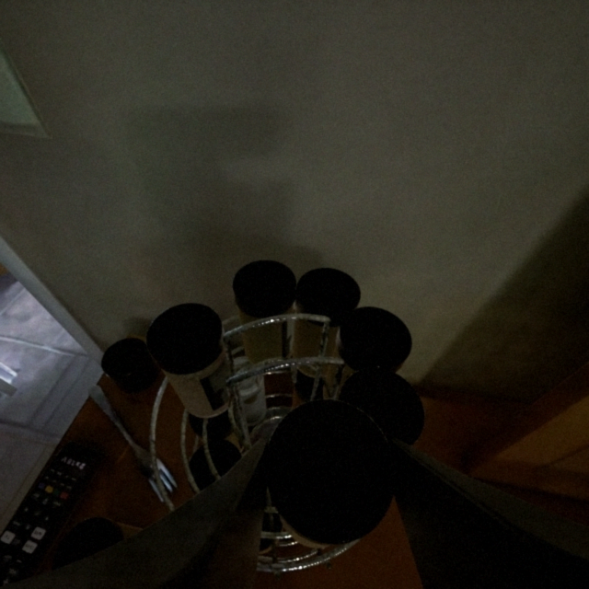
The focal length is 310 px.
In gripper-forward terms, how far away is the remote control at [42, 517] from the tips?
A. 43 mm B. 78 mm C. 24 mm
B. 78 mm
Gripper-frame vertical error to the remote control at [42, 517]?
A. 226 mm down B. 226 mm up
A. 226 mm down
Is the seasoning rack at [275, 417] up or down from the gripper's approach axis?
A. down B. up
A. down
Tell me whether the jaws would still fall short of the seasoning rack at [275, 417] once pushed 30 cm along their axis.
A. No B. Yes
A. No
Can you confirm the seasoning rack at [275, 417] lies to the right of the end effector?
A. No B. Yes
A. No
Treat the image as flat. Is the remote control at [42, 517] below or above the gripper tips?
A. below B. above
A. below
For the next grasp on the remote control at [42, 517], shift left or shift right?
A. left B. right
A. left
